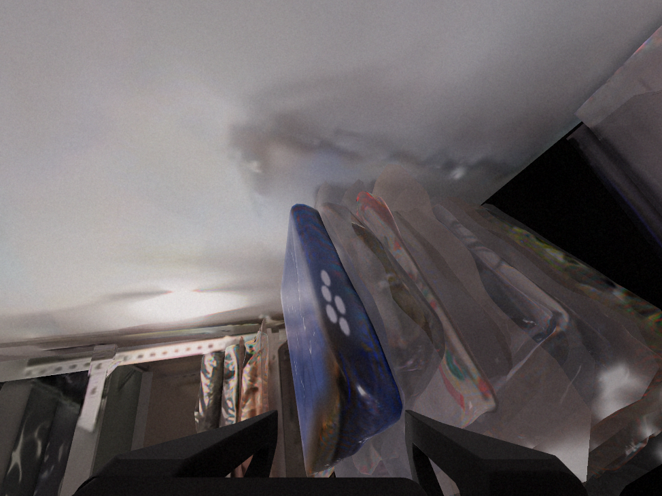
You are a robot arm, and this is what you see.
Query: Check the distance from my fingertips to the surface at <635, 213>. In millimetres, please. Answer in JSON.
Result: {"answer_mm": 325}
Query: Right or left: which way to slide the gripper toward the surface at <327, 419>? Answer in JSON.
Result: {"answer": "left"}
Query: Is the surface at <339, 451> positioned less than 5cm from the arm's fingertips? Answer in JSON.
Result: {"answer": false}
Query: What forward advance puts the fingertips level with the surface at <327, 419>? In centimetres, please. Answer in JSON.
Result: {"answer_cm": 5.9}
